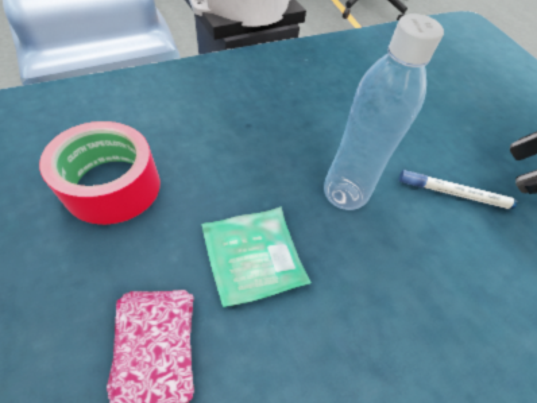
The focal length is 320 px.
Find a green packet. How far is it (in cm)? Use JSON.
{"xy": [250, 240], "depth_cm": 33.2}
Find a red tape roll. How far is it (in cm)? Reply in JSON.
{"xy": [119, 140], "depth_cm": 34.7}
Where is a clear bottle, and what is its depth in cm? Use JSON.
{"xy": [379, 117], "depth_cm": 25.9}
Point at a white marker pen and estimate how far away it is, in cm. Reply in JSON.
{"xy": [505, 202], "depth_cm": 38.8}
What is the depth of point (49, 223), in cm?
32.9
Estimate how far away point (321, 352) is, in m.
0.292
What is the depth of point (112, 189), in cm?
30.0
